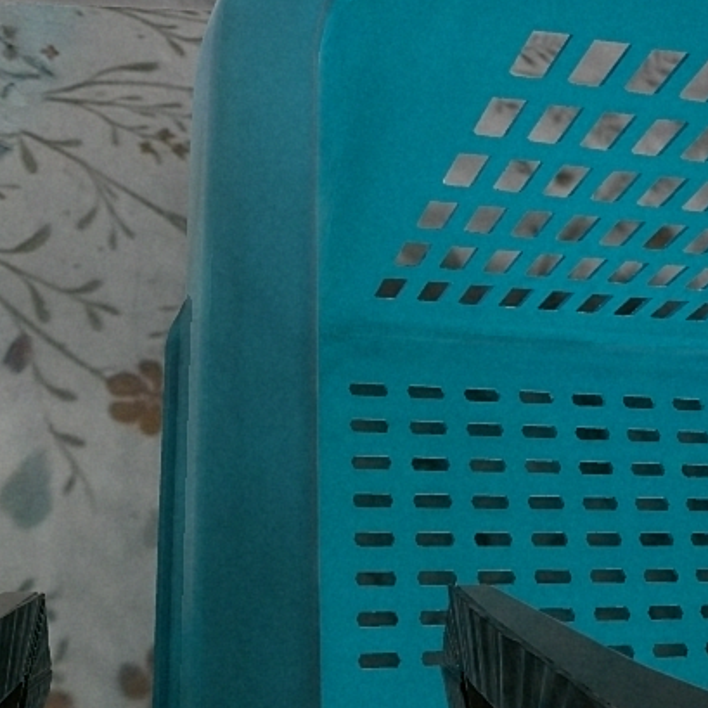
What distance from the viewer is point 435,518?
0.196m

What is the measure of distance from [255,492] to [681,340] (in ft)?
0.584

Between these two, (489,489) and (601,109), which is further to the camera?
(489,489)

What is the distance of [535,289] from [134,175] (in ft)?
0.334

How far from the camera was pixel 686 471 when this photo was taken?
22.9 cm

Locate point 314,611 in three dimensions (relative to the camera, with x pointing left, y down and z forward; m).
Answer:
(0.004, 0.026, 0.080)

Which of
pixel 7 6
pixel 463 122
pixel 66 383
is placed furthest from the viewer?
pixel 7 6

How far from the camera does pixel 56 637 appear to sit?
0.166 m

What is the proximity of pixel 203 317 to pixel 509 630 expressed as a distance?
0.045 m

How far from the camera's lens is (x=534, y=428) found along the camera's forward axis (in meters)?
0.217

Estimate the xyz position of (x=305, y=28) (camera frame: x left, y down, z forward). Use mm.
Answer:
(6, -38, 96)

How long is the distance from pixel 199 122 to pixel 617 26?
0.071 m

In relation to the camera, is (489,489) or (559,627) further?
(489,489)

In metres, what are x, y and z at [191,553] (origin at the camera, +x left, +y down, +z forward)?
(0.017, 0.020, 0.080)

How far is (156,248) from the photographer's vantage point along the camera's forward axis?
0.646 feet

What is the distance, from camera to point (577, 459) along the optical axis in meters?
0.213

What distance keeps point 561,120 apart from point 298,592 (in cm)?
20.4

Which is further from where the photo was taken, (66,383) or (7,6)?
(7,6)

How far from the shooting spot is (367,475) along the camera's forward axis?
0.193 metres

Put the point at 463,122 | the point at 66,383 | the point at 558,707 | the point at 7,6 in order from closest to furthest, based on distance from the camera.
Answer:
the point at 558,707
the point at 463,122
the point at 66,383
the point at 7,6

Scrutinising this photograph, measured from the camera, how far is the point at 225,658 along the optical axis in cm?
7.5

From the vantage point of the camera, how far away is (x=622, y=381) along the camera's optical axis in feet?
0.734

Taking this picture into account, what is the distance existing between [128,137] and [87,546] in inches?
3.99
